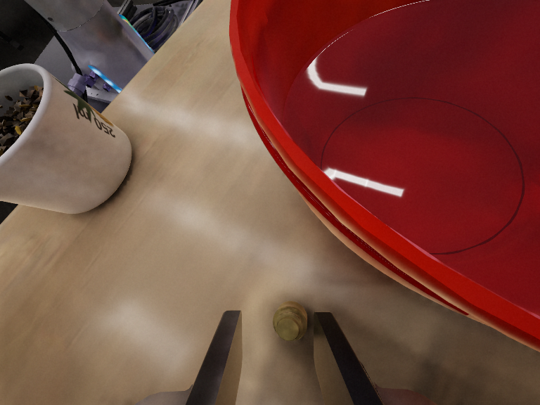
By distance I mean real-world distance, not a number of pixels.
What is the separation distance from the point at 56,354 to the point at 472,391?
20.7 centimetres

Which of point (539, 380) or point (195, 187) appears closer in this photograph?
point (539, 380)

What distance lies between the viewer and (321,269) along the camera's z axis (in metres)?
0.10

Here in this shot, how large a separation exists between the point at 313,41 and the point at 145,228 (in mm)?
141

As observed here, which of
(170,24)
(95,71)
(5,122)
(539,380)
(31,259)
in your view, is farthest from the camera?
(170,24)

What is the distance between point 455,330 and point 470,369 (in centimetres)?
1.3

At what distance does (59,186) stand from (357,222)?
0.16 m

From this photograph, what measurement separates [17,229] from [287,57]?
9.14 inches

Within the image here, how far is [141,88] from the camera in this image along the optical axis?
0.582 feet

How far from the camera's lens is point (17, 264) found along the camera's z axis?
144 mm

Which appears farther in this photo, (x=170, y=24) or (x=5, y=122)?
(x=170, y=24)

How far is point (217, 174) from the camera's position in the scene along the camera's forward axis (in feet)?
0.43

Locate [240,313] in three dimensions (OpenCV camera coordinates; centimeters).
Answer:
(-1.0, 3.9, 6.9)

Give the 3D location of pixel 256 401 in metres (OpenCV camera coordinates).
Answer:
(-0.006, 0.089, 0.089)

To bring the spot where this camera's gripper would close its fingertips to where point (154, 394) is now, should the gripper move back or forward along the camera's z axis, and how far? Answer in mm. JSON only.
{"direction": "back", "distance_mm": 29}

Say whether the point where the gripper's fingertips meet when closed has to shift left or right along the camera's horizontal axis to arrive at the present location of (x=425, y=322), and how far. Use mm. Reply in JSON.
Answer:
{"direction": "right", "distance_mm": 64}

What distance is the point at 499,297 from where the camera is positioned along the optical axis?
0.02 meters

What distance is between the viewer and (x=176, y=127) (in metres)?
0.15

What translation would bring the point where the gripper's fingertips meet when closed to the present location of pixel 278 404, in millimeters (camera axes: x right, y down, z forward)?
(1, 40, 15)

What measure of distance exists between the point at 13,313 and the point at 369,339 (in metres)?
0.22

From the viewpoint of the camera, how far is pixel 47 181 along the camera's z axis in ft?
0.36

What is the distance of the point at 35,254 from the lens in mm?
143

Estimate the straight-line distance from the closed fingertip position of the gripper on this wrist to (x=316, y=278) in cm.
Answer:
3.6

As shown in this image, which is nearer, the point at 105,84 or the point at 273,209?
the point at 273,209

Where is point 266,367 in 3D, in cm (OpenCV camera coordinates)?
(-0.2, 7.7, 9.2)

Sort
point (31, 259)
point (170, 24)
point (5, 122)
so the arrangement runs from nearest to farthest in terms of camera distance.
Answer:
point (5, 122) → point (31, 259) → point (170, 24)

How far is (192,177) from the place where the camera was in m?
0.14
